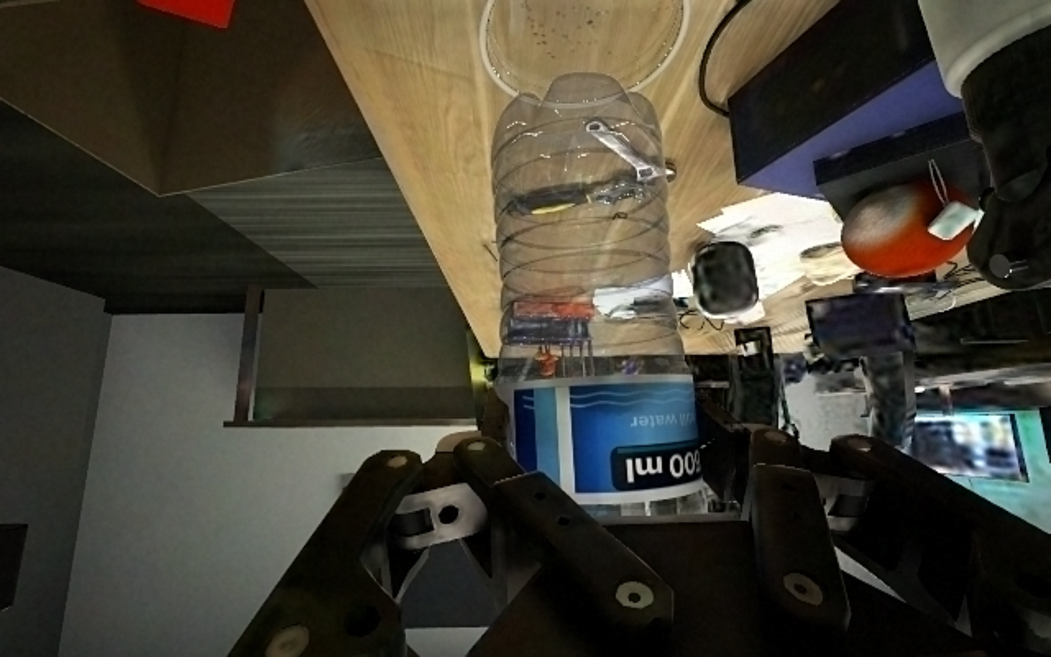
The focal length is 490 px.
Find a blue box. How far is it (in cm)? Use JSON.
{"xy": [836, 56], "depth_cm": 33.3}
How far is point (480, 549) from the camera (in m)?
0.117
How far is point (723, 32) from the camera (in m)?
0.359
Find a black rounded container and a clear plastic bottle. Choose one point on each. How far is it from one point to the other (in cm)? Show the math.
Black rounded container: pixel (733, 296), depth: about 72.3 cm
Clear plastic bottle: pixel (588, 250), depth: about 14.3 cm
Gap in the image plane: about 29.1 cm
Depth gap = 72.3 - 14.3 = 58.0 cm
Distance = sqrt(gap in the image plane^2 + depth gap^2) = sqrt(29.1^2 + 58.0^2) = 64.9 cm
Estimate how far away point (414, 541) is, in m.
0.114
